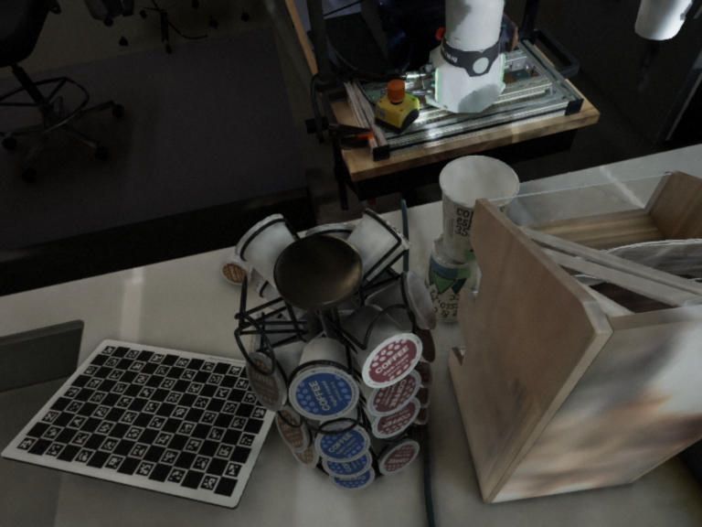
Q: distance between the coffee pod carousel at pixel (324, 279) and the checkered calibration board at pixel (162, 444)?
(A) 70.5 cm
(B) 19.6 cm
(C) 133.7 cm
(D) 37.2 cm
(D) 37.2 cm

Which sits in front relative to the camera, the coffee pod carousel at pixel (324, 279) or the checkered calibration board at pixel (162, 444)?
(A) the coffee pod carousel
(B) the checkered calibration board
(A) the coffee pod carousel

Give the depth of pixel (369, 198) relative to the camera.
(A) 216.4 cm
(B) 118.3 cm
(B) 118.3 cm

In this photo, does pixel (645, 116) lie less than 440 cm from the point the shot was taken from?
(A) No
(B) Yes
(B) Yes

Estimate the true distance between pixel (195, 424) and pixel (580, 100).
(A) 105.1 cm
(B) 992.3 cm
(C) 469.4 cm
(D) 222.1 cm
(A) 105.1 cm

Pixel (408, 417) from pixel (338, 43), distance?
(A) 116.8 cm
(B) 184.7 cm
(A) 116.8 cm

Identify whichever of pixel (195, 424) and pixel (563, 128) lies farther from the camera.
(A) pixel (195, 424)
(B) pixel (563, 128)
(B) pixel (563, 128)

